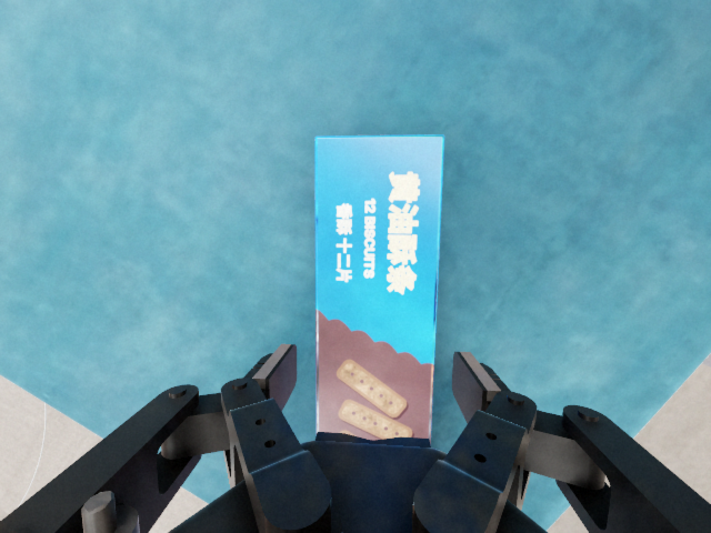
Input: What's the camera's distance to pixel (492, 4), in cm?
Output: 15.1 centimetres
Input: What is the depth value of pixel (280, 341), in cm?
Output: 18.2 centimetres
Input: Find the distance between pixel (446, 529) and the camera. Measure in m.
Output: 0.046 metres
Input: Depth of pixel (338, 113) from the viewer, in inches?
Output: 6.4 inches
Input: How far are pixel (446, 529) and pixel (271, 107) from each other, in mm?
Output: 190 millimetres
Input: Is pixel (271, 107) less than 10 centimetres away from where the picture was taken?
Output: no
